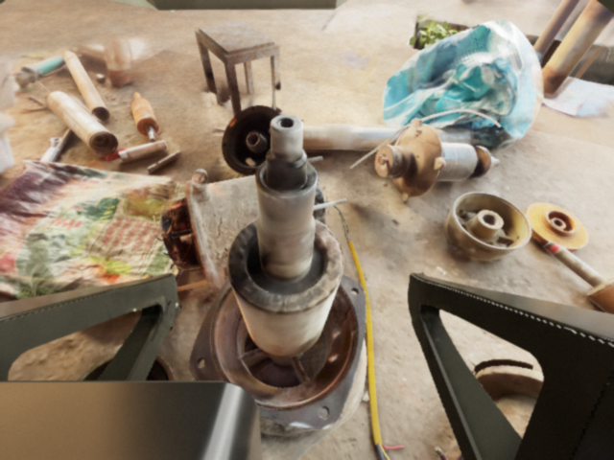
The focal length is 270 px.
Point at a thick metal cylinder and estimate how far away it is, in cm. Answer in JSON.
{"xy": [91, 129], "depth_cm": 102.6}
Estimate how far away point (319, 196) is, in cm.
65.9
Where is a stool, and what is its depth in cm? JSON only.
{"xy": [243, 47], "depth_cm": 100.5}
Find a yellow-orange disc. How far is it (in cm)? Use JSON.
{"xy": [544, 227], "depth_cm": 89.4}
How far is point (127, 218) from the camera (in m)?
0.895
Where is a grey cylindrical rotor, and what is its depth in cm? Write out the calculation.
Location: (276, 282)
Endpoints: (248, 224), (343, 255)
Span in the image = √((343 - 248)² + (255 - 224)²) = 100 px
True span ≈ 9.2 cm
Distance = focal length · true span / span in the image = 270 · 9.2 / 100 = 24.8 cm
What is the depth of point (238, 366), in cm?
39.4
